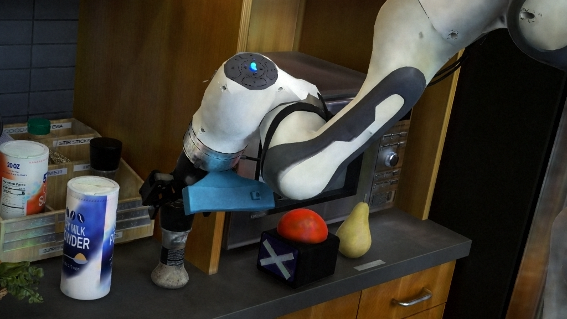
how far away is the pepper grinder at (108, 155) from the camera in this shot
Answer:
1.51 m
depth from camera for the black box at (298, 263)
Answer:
1.42 m
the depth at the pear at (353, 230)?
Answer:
1.57 m
